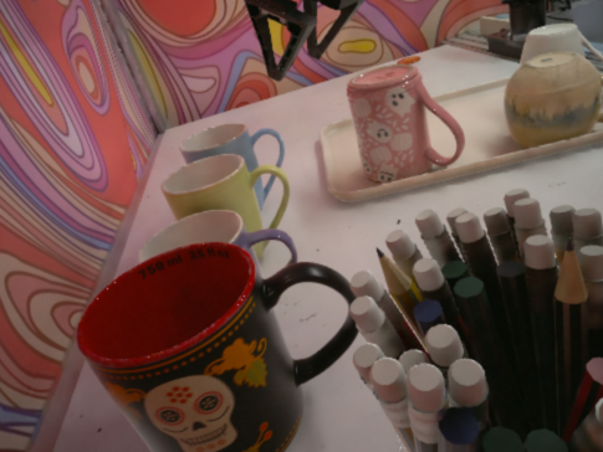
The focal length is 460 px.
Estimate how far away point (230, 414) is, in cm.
24.5
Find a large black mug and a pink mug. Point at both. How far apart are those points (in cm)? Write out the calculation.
Large black mug: at (205, 332), depth ≈ 22.2 cm
Pink mug: at (398, 93), depth ≈ 49.3 cm
Gap in the image plane ≈ 23.9 cm
Depth gap = 49.3 - 22.2 = 27.1 cm
Straight-line distance = √(gap in the image plane² + depth gap²) = √(23.9² + 27.1²) = 36.1 cm
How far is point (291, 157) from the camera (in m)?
0.715
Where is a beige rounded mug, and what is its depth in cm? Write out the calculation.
Location: (558, 97)
Edges: (560, 52), (580, 135)
Span in the image = √((580 - 560)² + (135 - 52)²) = 85 px
Physical span ≈ 9.8 cm
Distance from the camera = focal length · physical span / span in the image = 460 · 9.8 / 85 = 53.0 cm
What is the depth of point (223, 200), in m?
0.418
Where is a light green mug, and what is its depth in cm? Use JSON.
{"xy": [194, 183], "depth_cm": 48.0}
